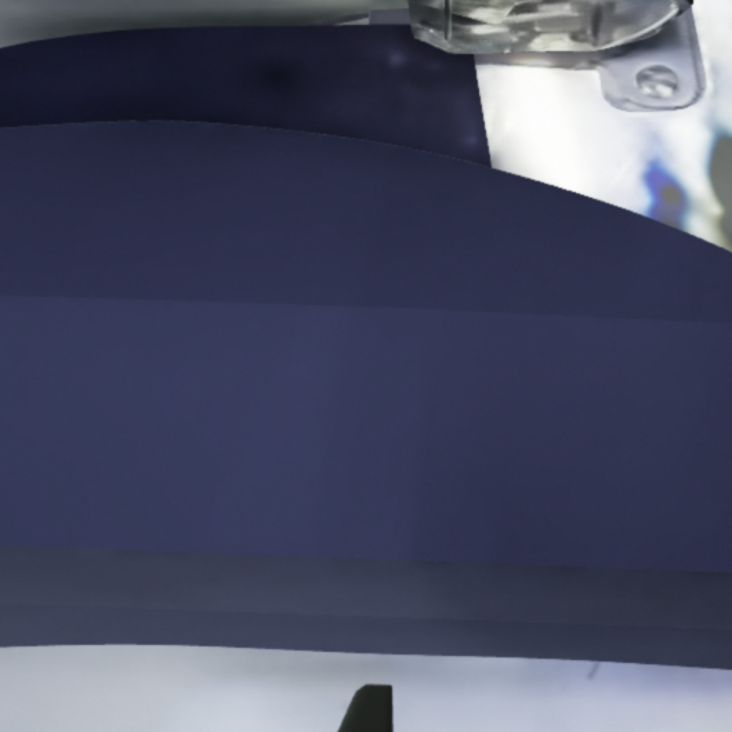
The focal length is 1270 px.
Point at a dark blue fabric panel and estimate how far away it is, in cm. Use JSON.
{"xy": [549, 463], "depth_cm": 19.2}
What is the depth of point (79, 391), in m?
0.197
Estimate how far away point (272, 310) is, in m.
0.200
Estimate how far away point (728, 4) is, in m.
0.242
